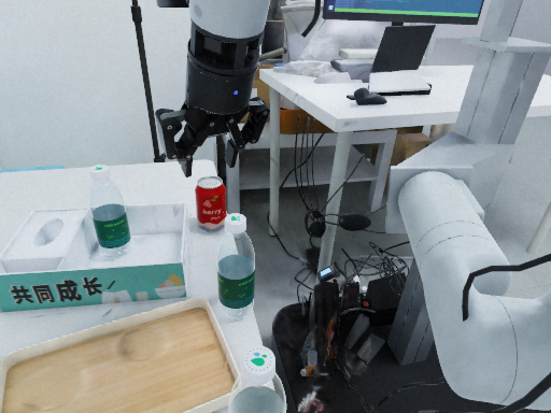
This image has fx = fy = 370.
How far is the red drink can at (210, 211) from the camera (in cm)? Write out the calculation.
Real size ≈ 12.2 cm
Edges: (209, 176), (212, 232)
Size in the image = sqrt((212 - 209)^2 + (232 - 176)^2) = 56 px
Depth = focal length * real size / size in the image = 370 * 12.2 / 56 = 80.6 cm
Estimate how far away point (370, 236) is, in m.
1.756
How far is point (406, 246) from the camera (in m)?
1.697
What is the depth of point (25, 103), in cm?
128.2
